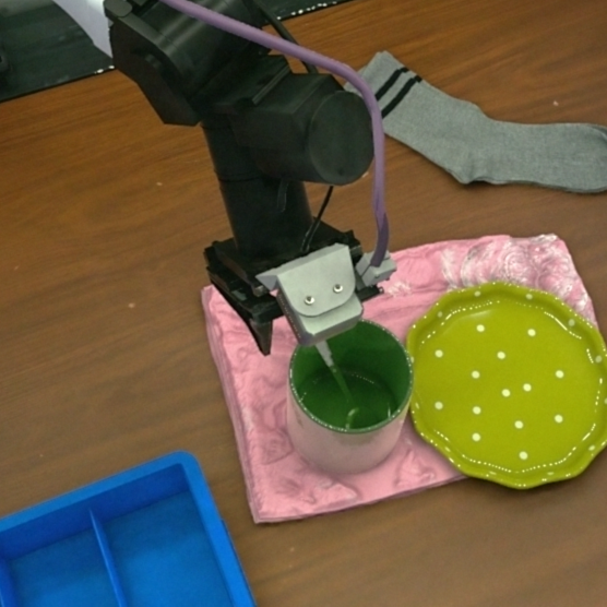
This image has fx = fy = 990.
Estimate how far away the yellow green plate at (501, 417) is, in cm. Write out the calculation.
Real span ~ 19.8 cm
Edge pixels: (509, 282), (520, 489)
Span in pixels = sqrt((520 - 509)**2 + (489 - 282)**2) = 207 px
Depth = focal length * real span / span in pixels = 990 * 19.8 / 207 = 94.7 cm
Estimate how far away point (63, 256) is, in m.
0.99
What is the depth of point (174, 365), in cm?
93.2
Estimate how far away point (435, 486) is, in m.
0.88
